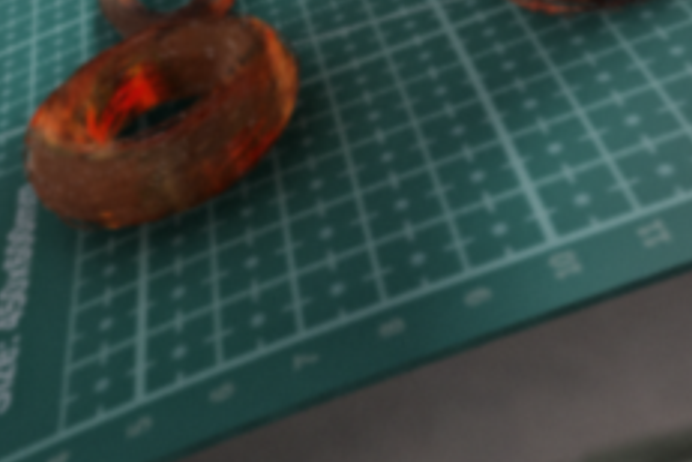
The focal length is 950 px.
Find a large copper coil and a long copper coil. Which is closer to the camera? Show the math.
Large copper coil: pixel (235, 118), depth ~ 13.2 cm
Long copper coil: pixel (124, 19), depth ~ 17.3 cm
Depths: 13.2 < 17.3
Closer: large copper coil
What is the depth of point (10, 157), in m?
0.165
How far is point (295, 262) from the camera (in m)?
0.122
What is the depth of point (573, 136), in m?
0.123
